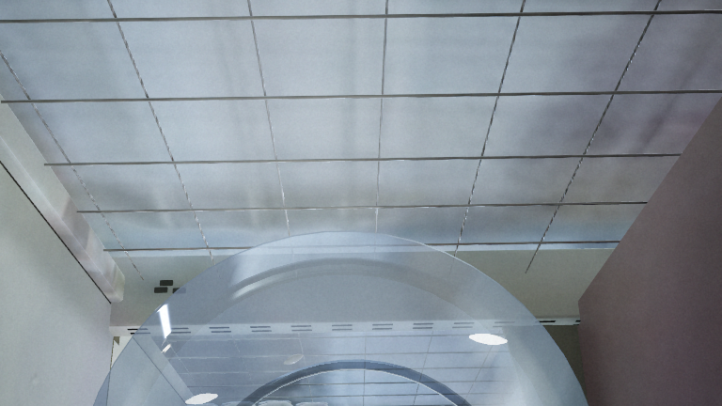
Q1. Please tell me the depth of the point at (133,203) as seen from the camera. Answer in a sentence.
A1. The distance from the camera to the point at (133,203) is 25.7 inches.

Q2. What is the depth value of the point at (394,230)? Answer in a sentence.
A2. The range from the camera to the point at (394,230) is 27.9 inches.

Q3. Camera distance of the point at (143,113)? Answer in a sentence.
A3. The picture puts the point at (143,113) at a depth of 21.1 inches.

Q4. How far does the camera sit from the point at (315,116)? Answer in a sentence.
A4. The depth at the point at (315,116) is 21.4 inches.

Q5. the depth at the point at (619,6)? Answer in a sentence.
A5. From where the picture was taken, the point at (619,6) is about 17.8 inches away.

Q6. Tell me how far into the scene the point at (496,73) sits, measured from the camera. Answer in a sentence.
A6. From the lens, the point at (496,73) is about 19.9 inches away.

